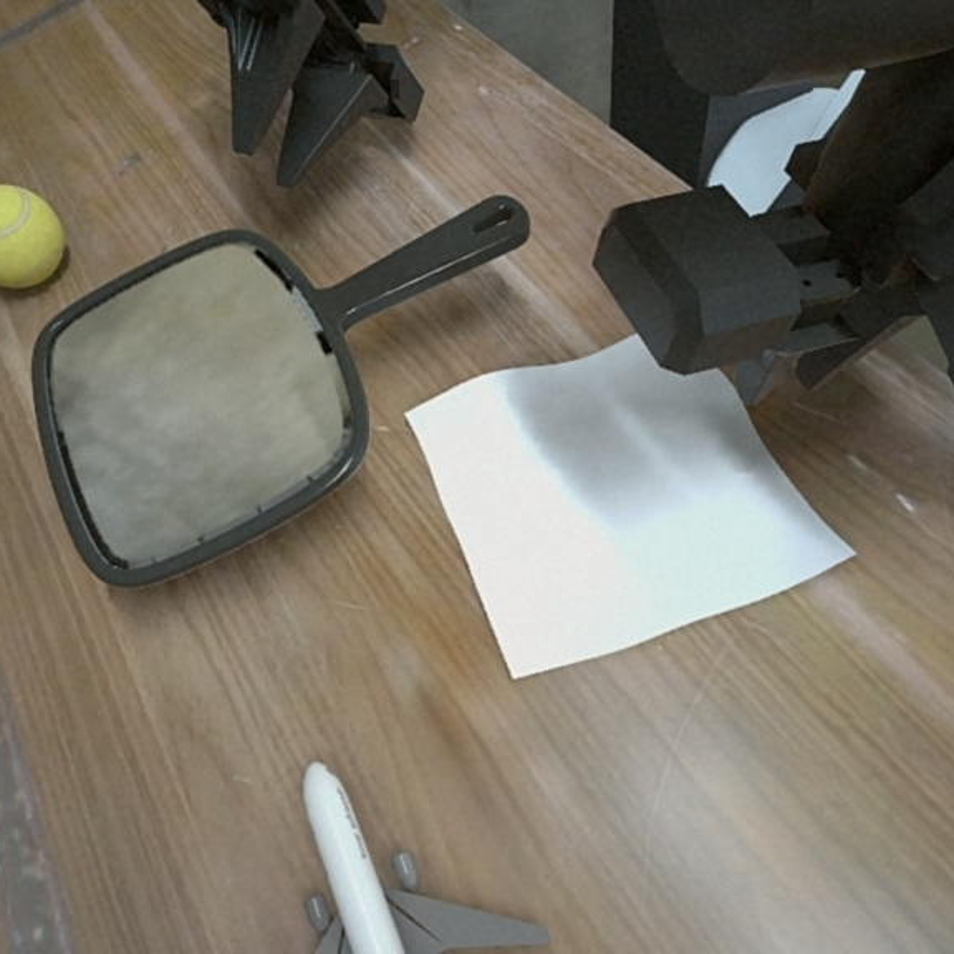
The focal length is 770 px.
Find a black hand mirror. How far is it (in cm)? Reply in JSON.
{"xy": [166, 380], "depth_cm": 37.8}
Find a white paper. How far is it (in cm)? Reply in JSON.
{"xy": [661, 494], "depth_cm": 35.3}
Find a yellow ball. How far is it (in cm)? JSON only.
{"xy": [10, 236], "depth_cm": 48.2}
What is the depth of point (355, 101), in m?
0.42
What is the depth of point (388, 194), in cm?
49.4
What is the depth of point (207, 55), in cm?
62.2
